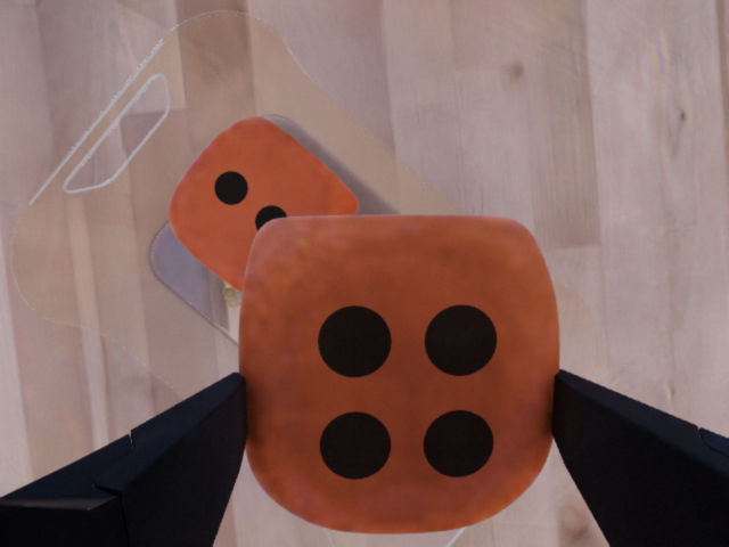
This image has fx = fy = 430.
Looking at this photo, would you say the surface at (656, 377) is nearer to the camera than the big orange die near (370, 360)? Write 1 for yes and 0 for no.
0
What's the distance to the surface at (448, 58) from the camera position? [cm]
29.8 cm.
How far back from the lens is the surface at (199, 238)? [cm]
21.8 cm.
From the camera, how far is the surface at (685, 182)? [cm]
30.5 cm.
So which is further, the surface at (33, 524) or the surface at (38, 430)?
The surface at (38, 430).
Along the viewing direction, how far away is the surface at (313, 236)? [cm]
9.9 cm.
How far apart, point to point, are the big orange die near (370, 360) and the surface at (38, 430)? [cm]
32.5 cm.
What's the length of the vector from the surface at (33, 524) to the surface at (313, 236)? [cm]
6.9 cm.
